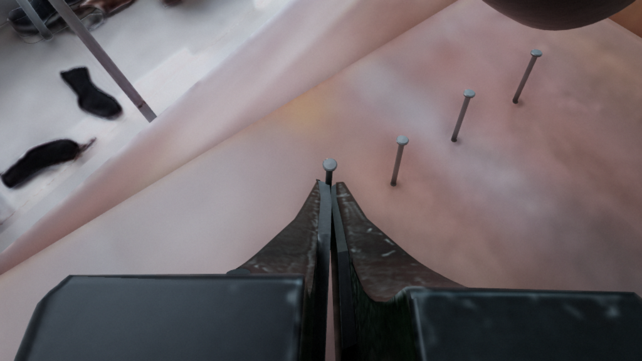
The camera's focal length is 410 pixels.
**Question:** Distance from camera: which is greater, the spot at (93, 37) or the black sock at (90, 95)?
**Answer:** black sock at (90, 95)

**Question:** Need depth of the nail at (328, 165) from the camera. Answer in cm. Just the number.
**Answer:** 12.9

**Question:** What is the depth value of the spot at (477, 251)? Answer in cm. Just the number.
**Answer:** 15.9

**Question:** For my depth test, please say which of the spot at (257, 237) and the spot at (560, 326) is the farther object.
**Answer:** spot at (257, 237)

**Question:** The black sock at (90, 95) from the nail at (328, 165), distance? Answer in cm. Just the number.
**Answer:** 122.6

**Question:** From this vantage point, how far off is the spot at (155, 331)? Answer in cm. Just the number.
**Answer:** 3.0

**Question:** Depth estimate for the spot at (437, 306), please. Answer in cm. Just the number.
**Answer:** 3.2

**Question:** How far into the scene is the spot at (577, 341), counting from the camera? Answer in cm. Just the number.
**Answer:** 3.0

